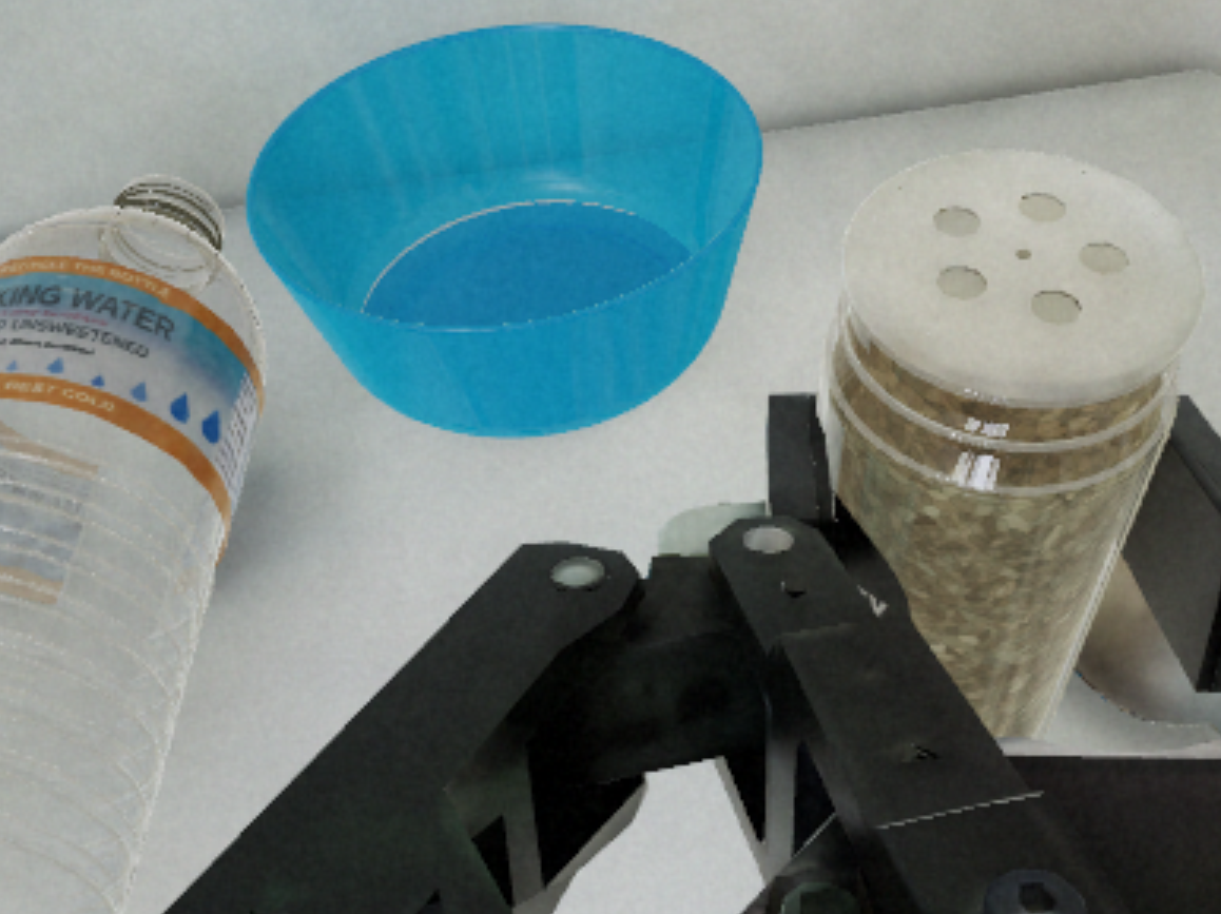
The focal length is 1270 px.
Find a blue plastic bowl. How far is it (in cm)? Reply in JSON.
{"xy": [637, 279], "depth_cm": 34.0}
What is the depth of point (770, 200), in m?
0.363
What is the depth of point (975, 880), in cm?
7.8
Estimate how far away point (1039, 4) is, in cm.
37.5
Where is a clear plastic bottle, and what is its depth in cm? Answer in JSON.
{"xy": [55, 589], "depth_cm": 21.3}
